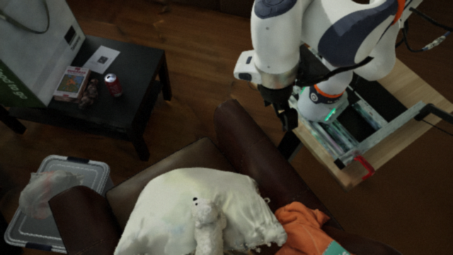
Input: Which is closest to the camera between the white paper card at pixel [98, 63] and the white plush bear at pixel [210, 245]?
Output: white plush bear
Input: Is the picture box at pixel [71, 81] more than 0.3 m wide, edge to edge? Return a boolean.
Output: False
